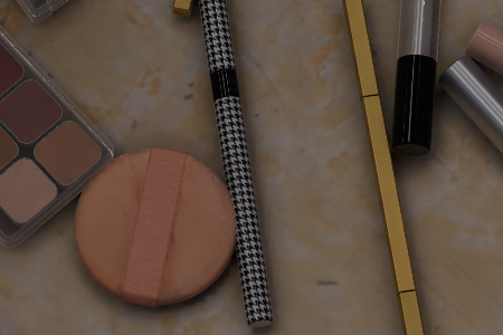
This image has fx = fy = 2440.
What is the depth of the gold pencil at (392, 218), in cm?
90.7
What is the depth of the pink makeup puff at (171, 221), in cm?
87.9
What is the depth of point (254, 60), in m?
0.891
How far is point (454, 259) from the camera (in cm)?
87.2
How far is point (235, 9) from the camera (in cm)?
89.6
